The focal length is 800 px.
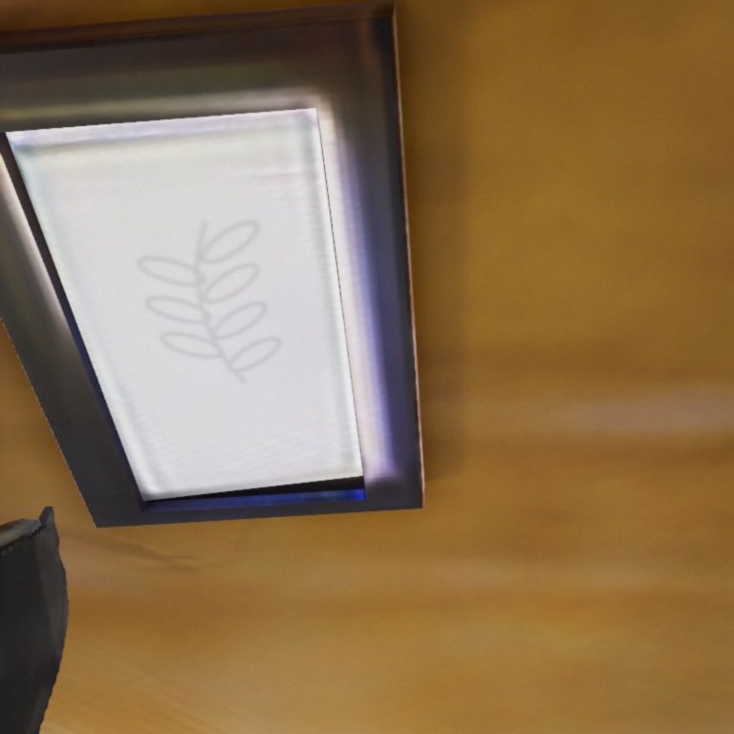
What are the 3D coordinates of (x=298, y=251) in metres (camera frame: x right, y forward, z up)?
(-0.017, 0.204, 0.029)

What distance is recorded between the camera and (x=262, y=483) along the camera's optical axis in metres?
0.25

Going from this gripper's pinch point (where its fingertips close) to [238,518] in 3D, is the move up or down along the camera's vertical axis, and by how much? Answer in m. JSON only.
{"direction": "down", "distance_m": 0.028}

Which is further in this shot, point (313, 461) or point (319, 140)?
point (313, 461)

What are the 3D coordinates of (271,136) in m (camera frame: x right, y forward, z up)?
(-0.022, 0.185, 0.053)

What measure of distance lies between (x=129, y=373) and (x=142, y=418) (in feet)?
0.06

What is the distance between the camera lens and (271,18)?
17.2cm

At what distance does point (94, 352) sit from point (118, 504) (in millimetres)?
60

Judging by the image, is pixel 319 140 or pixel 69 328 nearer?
pixel 319 140

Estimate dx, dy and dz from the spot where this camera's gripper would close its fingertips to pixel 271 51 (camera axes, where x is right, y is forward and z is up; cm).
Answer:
(-2.5, 8.5, 8.9)

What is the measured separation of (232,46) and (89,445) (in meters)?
0.13

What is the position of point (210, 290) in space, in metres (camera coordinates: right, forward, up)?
(-0.041, 0.210, 0.020)

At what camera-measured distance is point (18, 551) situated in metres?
0.07

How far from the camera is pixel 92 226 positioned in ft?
0.65

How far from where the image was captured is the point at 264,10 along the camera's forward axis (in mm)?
177

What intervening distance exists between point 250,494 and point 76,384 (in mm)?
67

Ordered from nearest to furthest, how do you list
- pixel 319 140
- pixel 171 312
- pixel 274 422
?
pixel 319 140
pixel 171 312
pixel 274 422

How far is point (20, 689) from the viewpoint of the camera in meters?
0.07

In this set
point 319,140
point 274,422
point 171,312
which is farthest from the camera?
point 274,422

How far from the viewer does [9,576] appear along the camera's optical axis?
7.3cm

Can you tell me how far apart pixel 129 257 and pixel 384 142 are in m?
0.07

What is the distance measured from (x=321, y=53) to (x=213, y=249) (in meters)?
0.06

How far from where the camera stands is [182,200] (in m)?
0.19

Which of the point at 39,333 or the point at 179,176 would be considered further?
the point at 39,333

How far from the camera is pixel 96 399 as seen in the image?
0.755ft

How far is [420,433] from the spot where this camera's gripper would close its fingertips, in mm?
168
